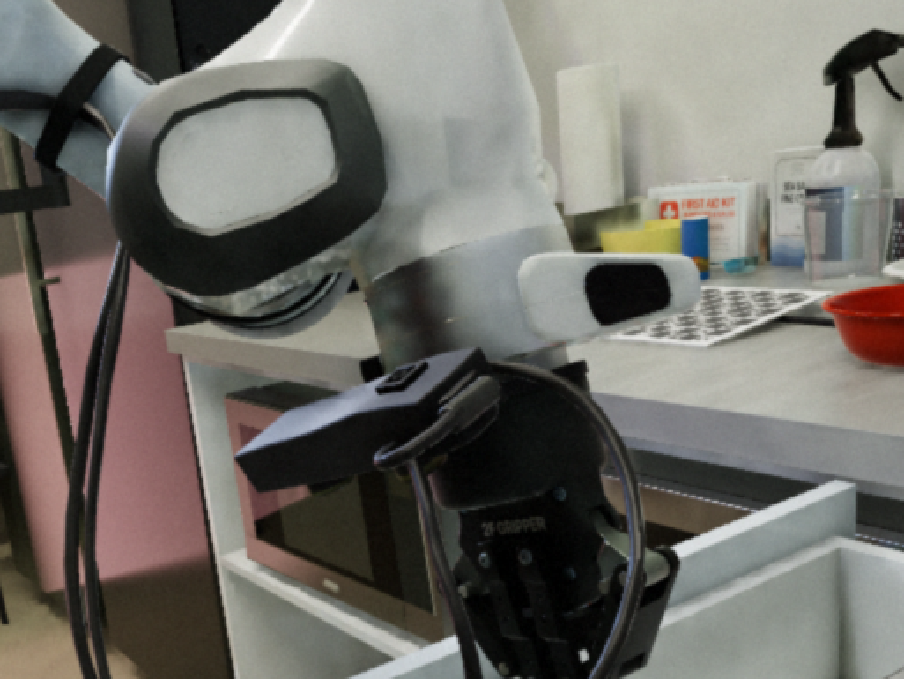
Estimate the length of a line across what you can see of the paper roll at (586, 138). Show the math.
True size: about 10.1 cm
Edge pixels: (560, 140), (621, 136)
Apparent size = sqrt((621 - 560)^2 + (140 - 136)^2) = 61 px
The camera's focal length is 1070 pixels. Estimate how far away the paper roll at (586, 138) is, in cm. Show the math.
Depth = focal length * true size / apparent size = 1070 * 10.1 / 61 = 177.2 cm
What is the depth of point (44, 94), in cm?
52.0
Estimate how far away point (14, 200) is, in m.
1.12
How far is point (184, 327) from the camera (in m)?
1.83
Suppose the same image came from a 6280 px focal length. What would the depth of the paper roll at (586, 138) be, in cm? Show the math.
Depth = focal length * true size / apparent size = 6280 * 10.1 / 61 = 1039.8 cm
